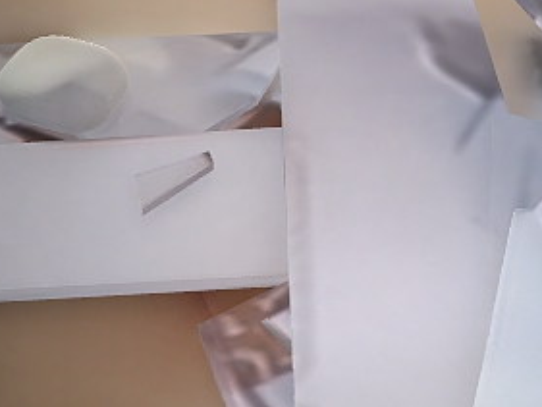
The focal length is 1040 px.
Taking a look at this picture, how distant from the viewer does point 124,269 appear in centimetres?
30.7

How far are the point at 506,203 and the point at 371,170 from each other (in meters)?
0.043

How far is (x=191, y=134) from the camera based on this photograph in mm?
360

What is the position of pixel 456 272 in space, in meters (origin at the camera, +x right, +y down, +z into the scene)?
(0.052, 0.020, 0.292)

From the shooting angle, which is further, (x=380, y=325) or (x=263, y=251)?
(x=263, y=251)

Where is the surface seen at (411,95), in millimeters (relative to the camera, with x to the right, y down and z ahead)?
(49, -37, 359)

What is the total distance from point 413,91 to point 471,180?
4.9cm

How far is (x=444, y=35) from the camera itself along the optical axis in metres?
0.393

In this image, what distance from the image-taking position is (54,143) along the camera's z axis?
349 mm

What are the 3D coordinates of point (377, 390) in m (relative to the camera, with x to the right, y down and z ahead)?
(0.026, 0.046, 0.257)

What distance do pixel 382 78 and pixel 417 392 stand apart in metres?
0.141

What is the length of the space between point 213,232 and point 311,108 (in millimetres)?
55

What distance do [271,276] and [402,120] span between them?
0.246ft

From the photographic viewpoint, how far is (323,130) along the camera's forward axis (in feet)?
1.106

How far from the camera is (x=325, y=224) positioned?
0.302m

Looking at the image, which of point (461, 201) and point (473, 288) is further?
point (461, 201)

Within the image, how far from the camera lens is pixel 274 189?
34.1 cm

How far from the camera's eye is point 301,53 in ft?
1.216

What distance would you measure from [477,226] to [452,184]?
2.0 centimetres

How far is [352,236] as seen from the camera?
29.9cm

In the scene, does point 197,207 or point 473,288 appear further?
point 197,207
